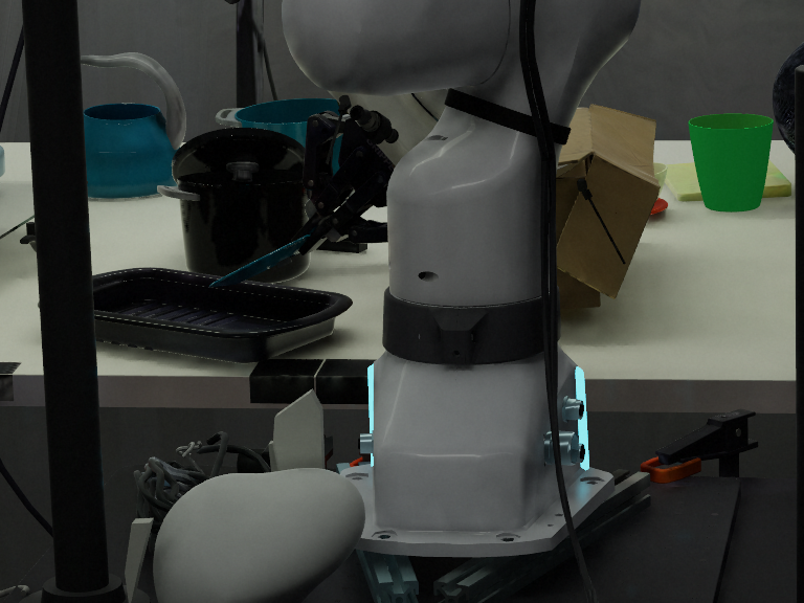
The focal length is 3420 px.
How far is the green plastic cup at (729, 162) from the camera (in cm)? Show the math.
Actual size ≈ 6.8 cm
Endpoints: (694, 162), (768, 162)
Size in pixels = 768 - 694 = 74 px
Distance from the camera = focal length × actual size / size in pixels = 3420 × 6.8 / 74 = 314.3 cm
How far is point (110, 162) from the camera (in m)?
3.273
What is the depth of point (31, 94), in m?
2.159
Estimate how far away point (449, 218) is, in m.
2.232
